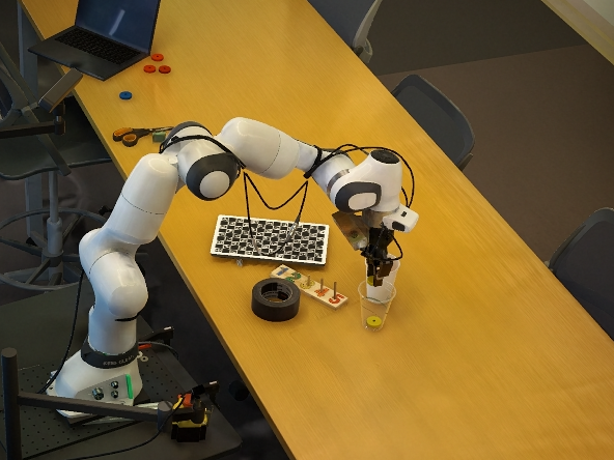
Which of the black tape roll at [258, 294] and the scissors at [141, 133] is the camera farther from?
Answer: the scissors
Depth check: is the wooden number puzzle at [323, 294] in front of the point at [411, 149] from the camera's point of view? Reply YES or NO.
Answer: YES
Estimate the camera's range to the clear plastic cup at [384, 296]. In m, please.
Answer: approximately 3.92 meters
